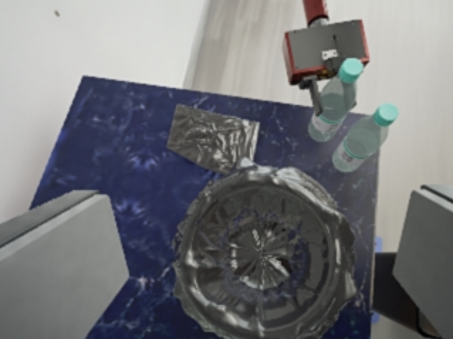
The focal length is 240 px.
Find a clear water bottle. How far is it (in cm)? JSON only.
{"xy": [338, 98], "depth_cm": 41.3}
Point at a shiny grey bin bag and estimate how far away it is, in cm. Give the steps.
Location: (314, 291)
Opposite edges: (192, 201), (337, 318)
Size in the image = sqrt((337 - 192)**2 + (318 - 201)**2) = 186 px
Actual size ~ 22.3 cm
Distance from the camera = focal length * actual size / size in the image = 240 * 22.3 / 186 = 28.8 cm
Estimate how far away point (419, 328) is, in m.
0.468
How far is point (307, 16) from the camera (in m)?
0.466
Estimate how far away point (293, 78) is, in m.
0.463
